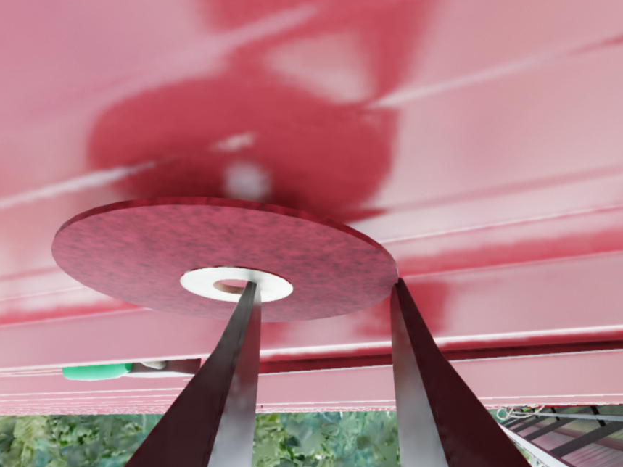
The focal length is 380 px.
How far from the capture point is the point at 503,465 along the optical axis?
0.251 ft

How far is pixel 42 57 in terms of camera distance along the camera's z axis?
0.229ft

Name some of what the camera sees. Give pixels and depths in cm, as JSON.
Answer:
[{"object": "cutting disc", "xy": [308, 282], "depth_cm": 12.2}]

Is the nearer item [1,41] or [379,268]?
[1,41]

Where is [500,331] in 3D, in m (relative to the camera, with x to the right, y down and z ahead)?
(0.092, 0.047, 0.182)

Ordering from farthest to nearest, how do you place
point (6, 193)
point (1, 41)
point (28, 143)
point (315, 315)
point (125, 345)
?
1. point (125, 345)
2. point (315, 315)
3. point (6, 193)
4. point (28, 143)
5. point (1, 41)

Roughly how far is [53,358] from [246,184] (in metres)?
0.260

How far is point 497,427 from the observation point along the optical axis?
3.25 inches

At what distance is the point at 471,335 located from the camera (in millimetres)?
187

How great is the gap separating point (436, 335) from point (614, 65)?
147 millimetres

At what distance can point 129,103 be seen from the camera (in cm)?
7.9

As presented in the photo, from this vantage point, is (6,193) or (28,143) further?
(6,193)

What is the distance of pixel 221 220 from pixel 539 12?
0.232ft

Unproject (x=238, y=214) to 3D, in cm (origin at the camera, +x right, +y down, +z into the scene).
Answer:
(-1.6, -0.4, 8.2)

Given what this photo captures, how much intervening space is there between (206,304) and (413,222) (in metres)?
0.084

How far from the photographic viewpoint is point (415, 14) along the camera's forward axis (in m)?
0.061

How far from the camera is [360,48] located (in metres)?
0.066

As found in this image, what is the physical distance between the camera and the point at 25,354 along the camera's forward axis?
287 millimetres
